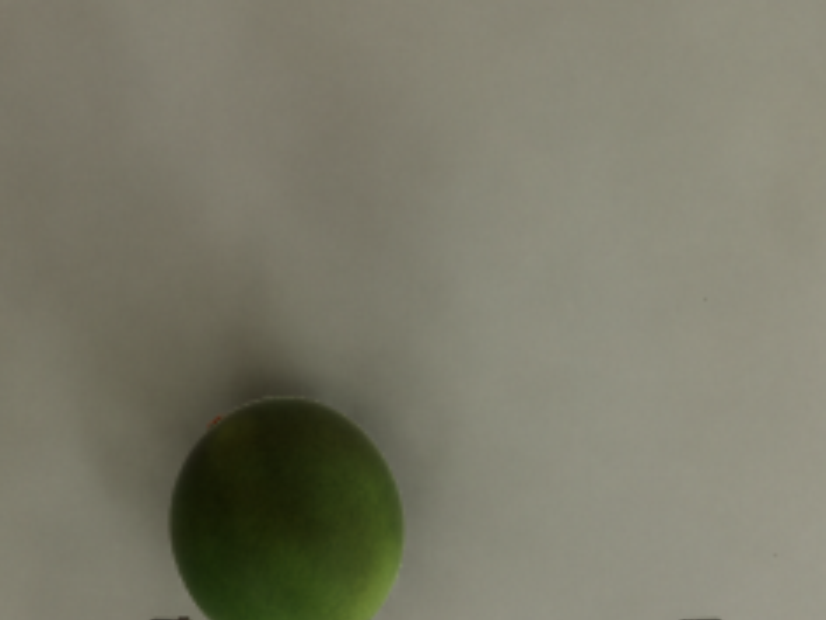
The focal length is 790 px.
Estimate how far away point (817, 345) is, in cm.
22.8
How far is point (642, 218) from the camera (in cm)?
22.9
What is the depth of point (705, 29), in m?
0.228
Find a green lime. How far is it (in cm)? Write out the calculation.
Location: (316, 562)
Edge pixels: (168, 525), (405, 525)
Apparent size = 405 − 168 = 237 px
True size ≈ 5.6 cm
Distance from the camera = focal length × true size ÷ apparent size = 790 × 5.6 ÷ 237 = 18.7 cm
